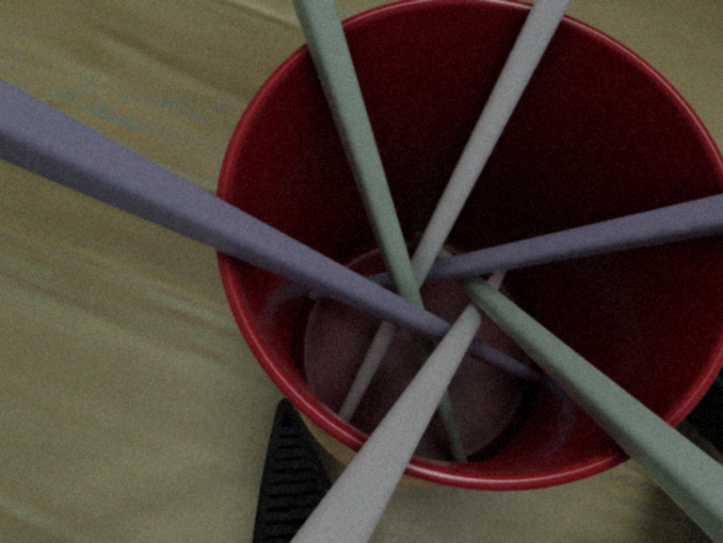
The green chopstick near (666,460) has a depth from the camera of 78 mm.
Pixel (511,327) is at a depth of 129 mm.
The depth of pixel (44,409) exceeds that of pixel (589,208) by 54 mm.
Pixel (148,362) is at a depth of 211 mm.
